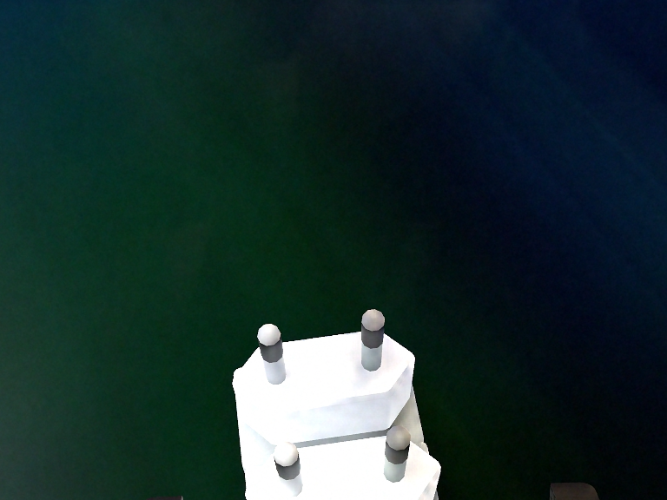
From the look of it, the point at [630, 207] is eleven inches from the camera.
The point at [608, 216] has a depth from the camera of ten inches.
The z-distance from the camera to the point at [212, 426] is nine inches.
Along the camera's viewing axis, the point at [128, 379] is nine inches out.
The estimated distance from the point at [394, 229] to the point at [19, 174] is five inches.
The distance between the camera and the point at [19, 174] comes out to eleven inches.
